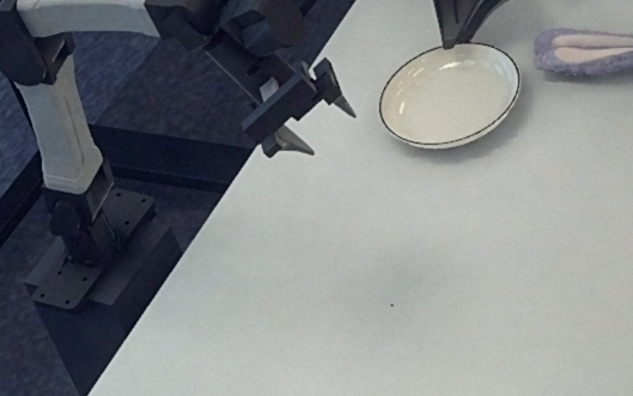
| the white plate at (468, 105) depth (centimetres) | 460 |
| the spot at (612, 187) distance to camera (centimetres) | 444 |
| farthest of the spot at (180, 305) and the spot at (200, 104) | spot at (200, 104) |
